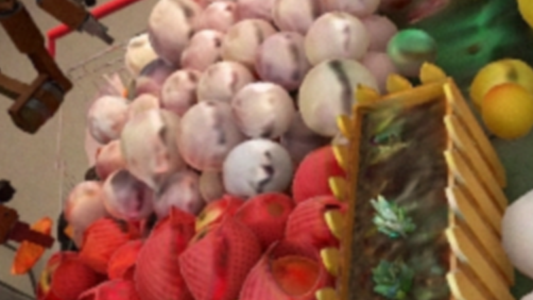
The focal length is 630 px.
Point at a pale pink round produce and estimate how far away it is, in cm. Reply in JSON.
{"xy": [209, 130], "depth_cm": 77.4}
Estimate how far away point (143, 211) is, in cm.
88.7
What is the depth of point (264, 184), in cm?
74.3
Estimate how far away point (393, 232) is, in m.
0.510
